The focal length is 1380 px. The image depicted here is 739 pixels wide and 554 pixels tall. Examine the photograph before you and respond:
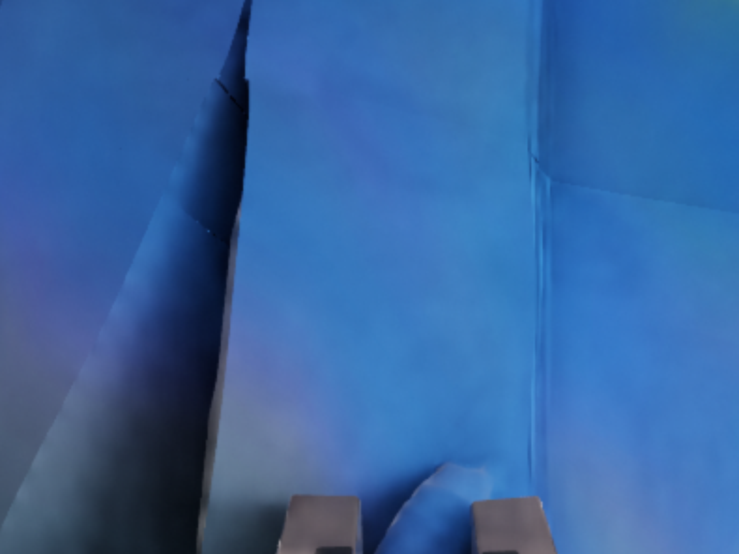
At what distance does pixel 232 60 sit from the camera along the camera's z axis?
0.697 feet

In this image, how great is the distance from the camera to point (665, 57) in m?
0.246

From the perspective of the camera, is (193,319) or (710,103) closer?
(193,319)

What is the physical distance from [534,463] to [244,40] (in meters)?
0.080

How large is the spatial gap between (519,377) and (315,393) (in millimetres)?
33

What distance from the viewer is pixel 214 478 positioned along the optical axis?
167 millimetres

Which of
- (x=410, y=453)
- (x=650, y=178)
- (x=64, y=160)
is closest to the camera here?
(x=410, y=453)

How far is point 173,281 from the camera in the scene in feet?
0.643

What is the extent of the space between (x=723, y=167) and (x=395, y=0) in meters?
0.067

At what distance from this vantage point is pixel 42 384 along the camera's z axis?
179 millimetres

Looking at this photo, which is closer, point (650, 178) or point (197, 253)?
point (197, 253)

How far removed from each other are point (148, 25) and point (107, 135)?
23 millimetres

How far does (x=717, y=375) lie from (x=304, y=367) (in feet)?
0.263

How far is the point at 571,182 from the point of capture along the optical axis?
9.34 inches

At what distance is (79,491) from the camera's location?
0.585 feet

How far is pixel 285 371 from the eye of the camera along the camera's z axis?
0.178m

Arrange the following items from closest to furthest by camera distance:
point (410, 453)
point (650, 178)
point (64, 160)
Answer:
point (410, 453) < point (64, 160) < point (650, 178)

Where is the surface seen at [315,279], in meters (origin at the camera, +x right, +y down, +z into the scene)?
(-0.007, 0.000, 0.188)

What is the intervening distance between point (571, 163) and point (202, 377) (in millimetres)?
78

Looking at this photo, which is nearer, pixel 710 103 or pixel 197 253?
pixel 197 253

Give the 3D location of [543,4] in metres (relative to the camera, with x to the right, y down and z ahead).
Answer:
(0.030, -0.048, 0.239)

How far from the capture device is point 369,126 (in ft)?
0.682

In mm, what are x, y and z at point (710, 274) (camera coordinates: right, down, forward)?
(59, 0, 237)
